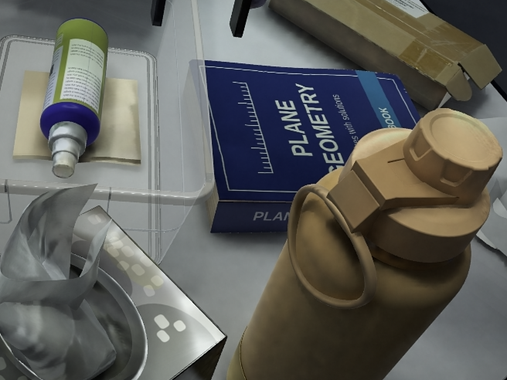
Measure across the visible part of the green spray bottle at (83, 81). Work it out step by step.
Actual span: about 4.9 cm
Edge pixels: (49, 76), (104, 85)
Span in the image = sqrt((104 - 49)^2 + (85 - 76)^2) = 56 px
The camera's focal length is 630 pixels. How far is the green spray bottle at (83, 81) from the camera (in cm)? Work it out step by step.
Depth = focal length * actual span / span in the image = 630 * 4.9 / 56 = 55.1 cm
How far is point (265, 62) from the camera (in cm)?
73.2
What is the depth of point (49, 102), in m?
0.538
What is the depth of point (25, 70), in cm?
61.9
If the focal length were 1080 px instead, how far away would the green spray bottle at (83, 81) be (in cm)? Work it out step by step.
Depth = focal length * actual span / span in the image = 1080 * 4.9 / 56 = 94.5 cm
